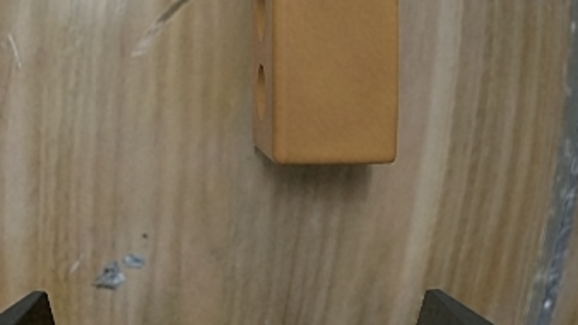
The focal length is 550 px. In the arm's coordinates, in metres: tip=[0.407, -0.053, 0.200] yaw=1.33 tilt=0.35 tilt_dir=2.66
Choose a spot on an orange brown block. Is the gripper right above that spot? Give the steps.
Orange brown block: pixel (298, 81)
Going straight down, the gripper lands at: (206, 194)
Offset right in the picture ≈ 0.025 m
Offset up in the picture ≈ 0.046 m
Picture right, in the arm's axes = (cos(yaw), sin(yaw)) = (cos(1.33), sin(1.33)) = (0.238, 0.971)
Picture up, in the arm's axes = (-sin(yaw), cos(yaw)) = (-0.971, 0.238)
Move = offset right * picture right + offset up * picture up = 0.025 * (0.238, 0.971) + 0.046 * (-0.971, 0.238) = (-0.039, 0.035) m
New position = tip + move = (0.407, -0.053) + (-0.039, 0.035) = (0.368, -0.018) m
Length of the move = sqrt((-0.039)^2 + 0.035^2) = 0.052 m
Lined up (within 0.02 m)? 0.052 >= 0.02, so no
